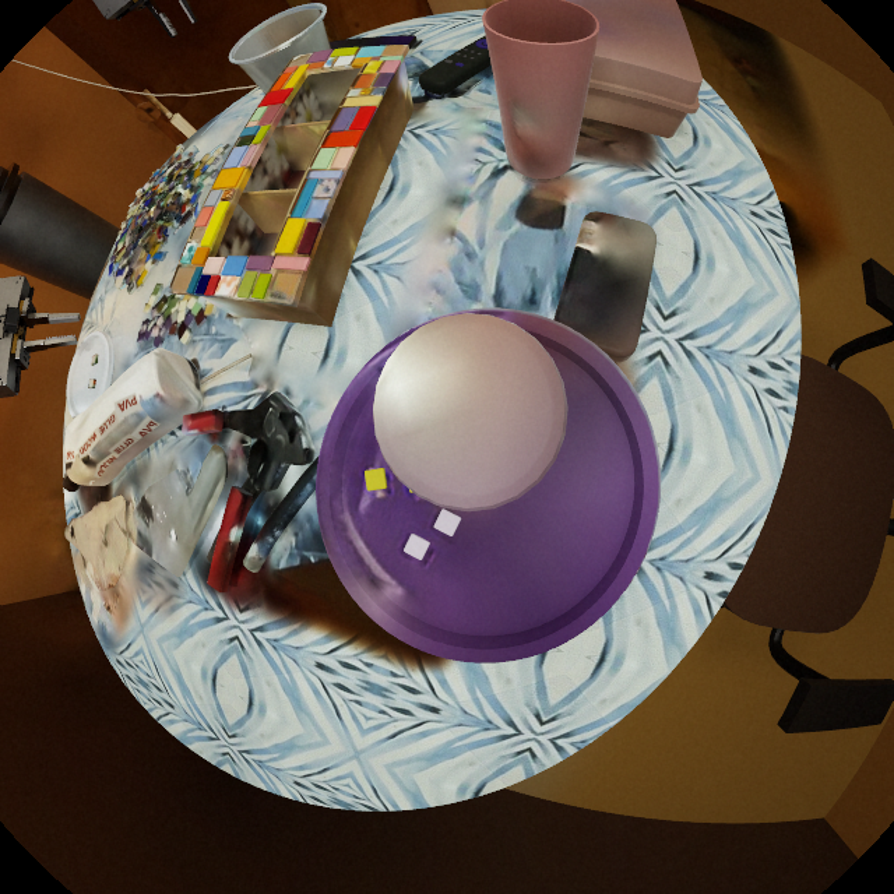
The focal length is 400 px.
What width must the gripper clear to close on the short cylinder seen at <463, 401>?
[A] 5.1 cm
[B] 8.0 cm
-> B
